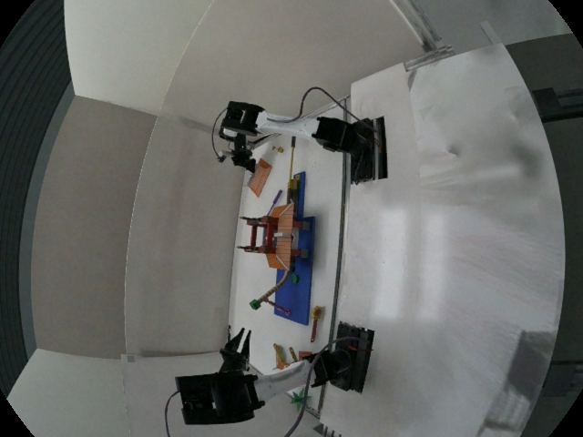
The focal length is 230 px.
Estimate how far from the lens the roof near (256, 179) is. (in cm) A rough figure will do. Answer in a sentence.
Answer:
The roof near (256, 179) is at a depth of 111 cm.
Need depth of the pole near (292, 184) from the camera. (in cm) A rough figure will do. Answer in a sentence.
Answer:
The distance between the lens and the pole near (292, 184) is 85 cm.
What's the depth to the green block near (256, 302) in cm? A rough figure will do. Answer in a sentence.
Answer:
The range from the camera to the green block near (256, 302) is 70 cm.
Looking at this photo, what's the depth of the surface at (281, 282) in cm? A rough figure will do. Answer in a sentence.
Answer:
The estimated depth of the surface at (281, 282) from the camera is 77 cm.
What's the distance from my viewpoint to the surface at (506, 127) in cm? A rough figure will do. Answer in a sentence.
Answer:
By my estimate, the surface at (506, 127) is 33 cm from the camera.
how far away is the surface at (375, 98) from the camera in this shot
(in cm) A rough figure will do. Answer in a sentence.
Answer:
The depth at the surface at (375, 98) is 65 cm.
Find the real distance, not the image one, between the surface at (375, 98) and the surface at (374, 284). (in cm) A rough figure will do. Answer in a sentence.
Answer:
The surface at (374, 284) lies at a distance from the surface at (375, 98) of about 57 cm.
